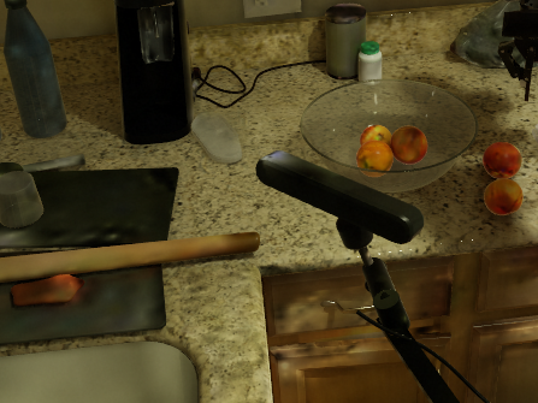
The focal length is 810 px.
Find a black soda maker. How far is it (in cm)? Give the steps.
Location: (154, 59)
Endpoints: (115, 23), (186, 18)
Size in pixels = sqrt((186 - 115)^2 + (23 - 18)^2) = 71 px
True size: about 12.4 cm
Distance = focal length * true size / size in pixels = 810 * 12.4 / 71 = 141.5 cm
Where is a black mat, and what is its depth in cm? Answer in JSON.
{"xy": [65, 221], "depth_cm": 133.1}
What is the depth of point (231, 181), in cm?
142.4
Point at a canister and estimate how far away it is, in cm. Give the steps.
Location: (337, 17)
Endpoints: (346, 3), (346, 80)
Size in pixels = 80 - 3 = 77 px
True size: about 16.1 cm
Distance = focal length * true size / size in pixels = 810 * 16.1 / 77 = 169.4 cm
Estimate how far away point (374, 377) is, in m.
1.436
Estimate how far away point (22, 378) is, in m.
1.138
